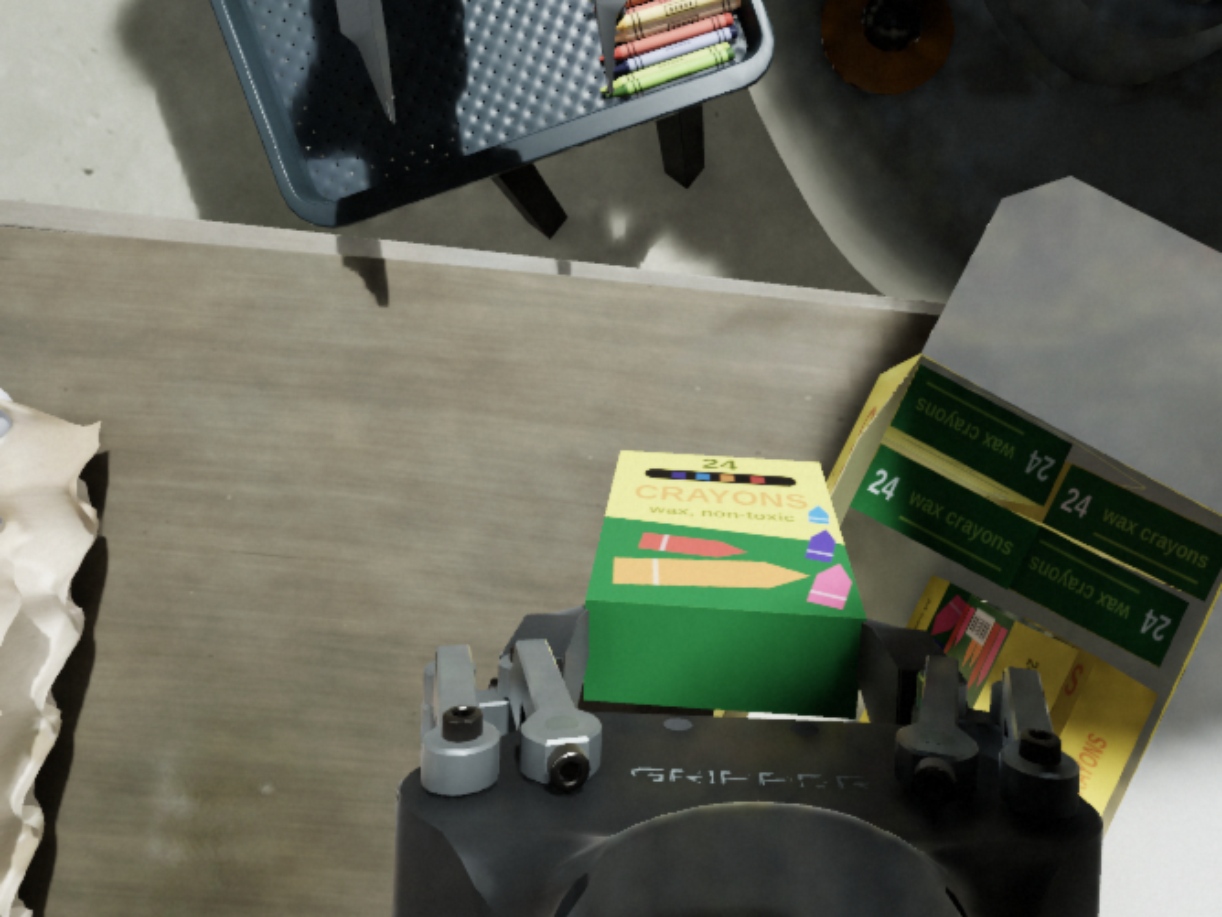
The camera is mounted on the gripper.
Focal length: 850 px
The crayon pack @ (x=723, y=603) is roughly 6.8 cm across.
